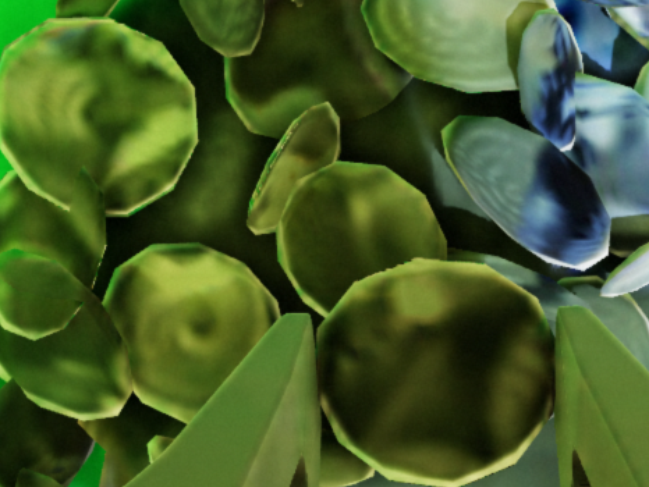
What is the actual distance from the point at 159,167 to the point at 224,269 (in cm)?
1.8

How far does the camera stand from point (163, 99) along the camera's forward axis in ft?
0.47

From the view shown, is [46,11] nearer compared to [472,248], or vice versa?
[472,248]

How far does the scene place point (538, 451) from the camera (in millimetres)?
156

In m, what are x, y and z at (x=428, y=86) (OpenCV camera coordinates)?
(0.014, -0.021, 0.151)

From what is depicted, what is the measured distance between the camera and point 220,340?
5.98 inches

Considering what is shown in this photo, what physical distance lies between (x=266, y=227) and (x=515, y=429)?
50mm

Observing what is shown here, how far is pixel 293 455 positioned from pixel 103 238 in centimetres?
5.5

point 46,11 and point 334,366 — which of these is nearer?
point 334,366

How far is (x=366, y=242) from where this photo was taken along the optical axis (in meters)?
0.15

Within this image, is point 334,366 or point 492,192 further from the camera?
point 492,192

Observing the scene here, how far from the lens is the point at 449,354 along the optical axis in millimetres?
117

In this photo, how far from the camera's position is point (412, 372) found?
11.9cm

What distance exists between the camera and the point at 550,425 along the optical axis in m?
0.15

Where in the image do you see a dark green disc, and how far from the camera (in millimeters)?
[472,383], 118 millimeters

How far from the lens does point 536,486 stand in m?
0.16

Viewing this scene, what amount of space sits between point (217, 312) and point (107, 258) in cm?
2.1

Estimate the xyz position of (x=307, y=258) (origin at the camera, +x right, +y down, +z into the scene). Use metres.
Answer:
(-0.002, 0.002, 0.153)
